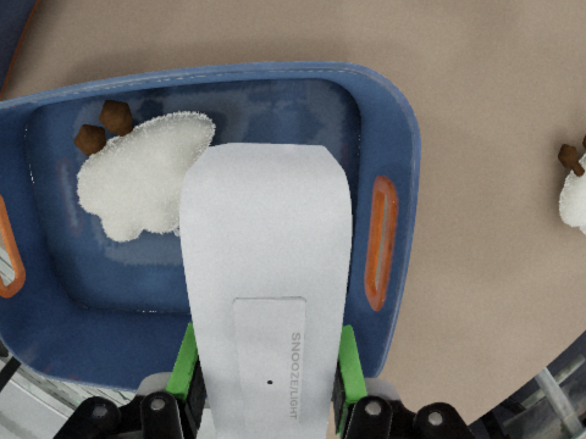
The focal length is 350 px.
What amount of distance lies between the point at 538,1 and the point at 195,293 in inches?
12.31

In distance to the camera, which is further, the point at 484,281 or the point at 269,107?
the point at 484,281

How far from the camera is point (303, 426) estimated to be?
0.123m

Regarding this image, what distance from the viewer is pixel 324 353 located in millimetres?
107

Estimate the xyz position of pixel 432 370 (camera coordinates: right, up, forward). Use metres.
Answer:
(0.152, -0.161, 0.335)

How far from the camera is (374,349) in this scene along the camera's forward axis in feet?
0.680

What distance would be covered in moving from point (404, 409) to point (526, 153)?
24.5cm

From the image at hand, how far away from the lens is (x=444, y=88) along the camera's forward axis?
226mm

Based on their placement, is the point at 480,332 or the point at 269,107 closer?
the point at 269,107

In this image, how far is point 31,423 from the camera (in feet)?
1.761

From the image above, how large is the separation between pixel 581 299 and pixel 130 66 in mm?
505

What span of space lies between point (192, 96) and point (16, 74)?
0.163 m

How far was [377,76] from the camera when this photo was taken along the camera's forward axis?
134 mm

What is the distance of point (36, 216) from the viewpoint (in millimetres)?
239

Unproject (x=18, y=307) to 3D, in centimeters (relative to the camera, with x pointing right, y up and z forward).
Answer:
(-21.6, -6.8, 21.3)

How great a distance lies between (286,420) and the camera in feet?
0.388

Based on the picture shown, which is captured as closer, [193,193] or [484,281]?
[193,193]
